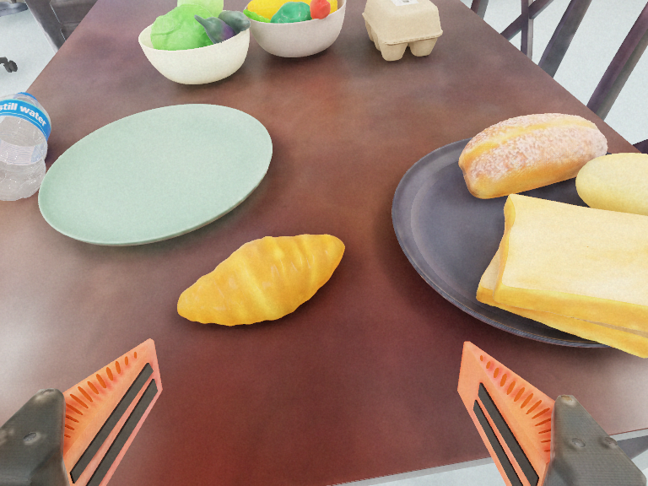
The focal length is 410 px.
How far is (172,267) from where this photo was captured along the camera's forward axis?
386 millimetres

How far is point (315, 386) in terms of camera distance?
0.296 meters

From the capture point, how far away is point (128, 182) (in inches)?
18.64

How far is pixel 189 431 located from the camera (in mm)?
280

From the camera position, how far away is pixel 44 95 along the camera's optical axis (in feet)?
2.179

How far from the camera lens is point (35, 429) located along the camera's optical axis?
0.118m

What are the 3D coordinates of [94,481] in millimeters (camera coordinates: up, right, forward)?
(-75, -72, 127)

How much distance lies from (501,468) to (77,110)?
2.333 feet

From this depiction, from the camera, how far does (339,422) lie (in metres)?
0.277

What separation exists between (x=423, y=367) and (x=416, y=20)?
0.522m

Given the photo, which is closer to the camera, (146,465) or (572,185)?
(146,465)

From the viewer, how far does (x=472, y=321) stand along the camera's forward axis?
322mm

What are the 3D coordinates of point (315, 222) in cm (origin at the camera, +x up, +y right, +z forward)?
(2.1, -0.8, 41.3)

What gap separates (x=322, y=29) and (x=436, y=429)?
58.8 cm

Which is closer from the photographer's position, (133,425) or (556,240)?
(133,425)

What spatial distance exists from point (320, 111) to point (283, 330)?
0.345m

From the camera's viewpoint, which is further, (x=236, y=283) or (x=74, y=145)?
(x=74, y=145)
